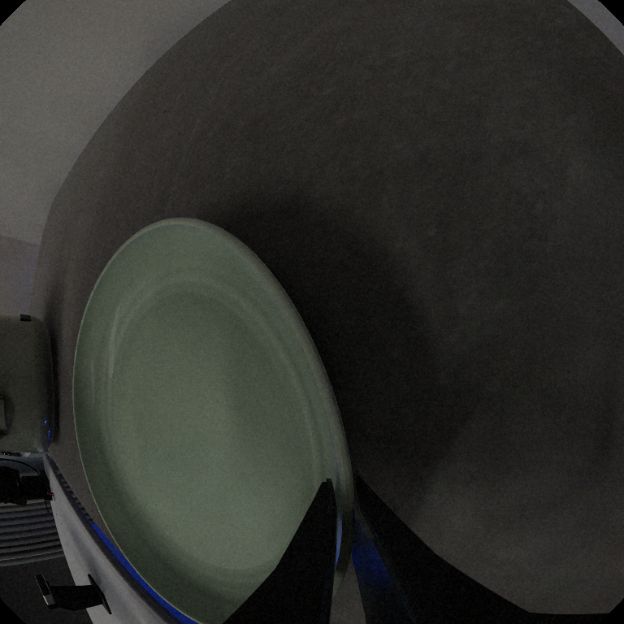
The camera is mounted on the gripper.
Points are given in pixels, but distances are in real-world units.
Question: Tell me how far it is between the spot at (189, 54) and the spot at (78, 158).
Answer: about 24.0 inches

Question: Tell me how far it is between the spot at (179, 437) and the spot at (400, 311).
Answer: about 4.4 inches

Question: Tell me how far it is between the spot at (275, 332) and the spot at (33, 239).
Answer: about 69.5 inches

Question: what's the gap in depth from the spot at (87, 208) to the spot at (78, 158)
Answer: about 9.3 inches

